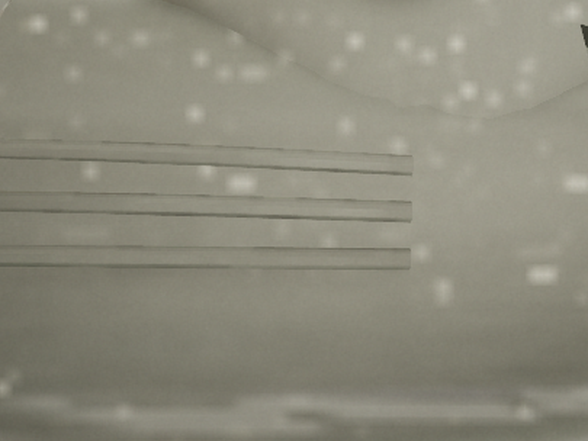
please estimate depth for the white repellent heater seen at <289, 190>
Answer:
8 cm
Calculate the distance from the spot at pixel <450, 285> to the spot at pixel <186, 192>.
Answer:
2 cm
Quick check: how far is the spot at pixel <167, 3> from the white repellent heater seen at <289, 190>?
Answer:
2 cm
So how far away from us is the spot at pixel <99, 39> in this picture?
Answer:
8 cm
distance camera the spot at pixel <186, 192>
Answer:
8 cm
